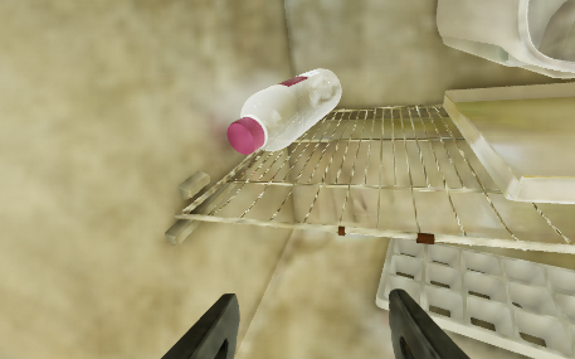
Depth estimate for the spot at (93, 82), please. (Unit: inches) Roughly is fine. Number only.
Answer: 5
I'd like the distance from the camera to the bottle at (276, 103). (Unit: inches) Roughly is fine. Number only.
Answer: 9
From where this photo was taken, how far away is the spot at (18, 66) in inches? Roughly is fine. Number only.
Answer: 4
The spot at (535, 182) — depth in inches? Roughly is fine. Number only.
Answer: 5
